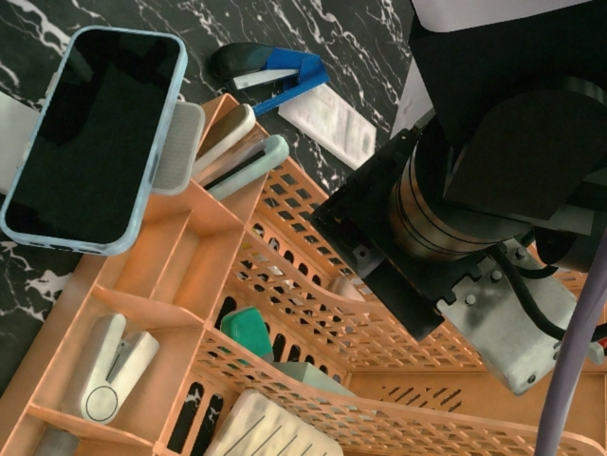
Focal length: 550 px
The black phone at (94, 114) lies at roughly 33.1 centimetres from the camera.
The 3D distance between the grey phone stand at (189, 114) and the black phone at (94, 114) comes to 5.6 centimetres.
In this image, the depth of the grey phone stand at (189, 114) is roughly 34.5 centimetres.
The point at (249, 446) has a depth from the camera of 45.3 centimetres.
